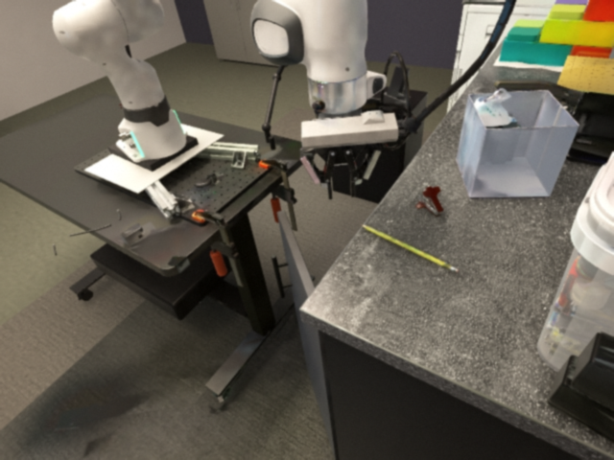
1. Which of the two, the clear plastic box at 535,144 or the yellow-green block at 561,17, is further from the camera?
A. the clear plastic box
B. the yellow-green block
B
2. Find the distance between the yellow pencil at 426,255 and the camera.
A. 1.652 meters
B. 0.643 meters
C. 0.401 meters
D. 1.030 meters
B
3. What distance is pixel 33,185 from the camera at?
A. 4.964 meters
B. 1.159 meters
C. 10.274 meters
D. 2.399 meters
B
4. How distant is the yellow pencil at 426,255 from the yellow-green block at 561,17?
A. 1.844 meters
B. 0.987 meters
B
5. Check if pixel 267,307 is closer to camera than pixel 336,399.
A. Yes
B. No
B
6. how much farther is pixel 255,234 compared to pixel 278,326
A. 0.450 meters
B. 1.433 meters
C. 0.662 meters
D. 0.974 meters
A
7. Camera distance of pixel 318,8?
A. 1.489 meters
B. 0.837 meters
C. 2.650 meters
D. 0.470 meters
D
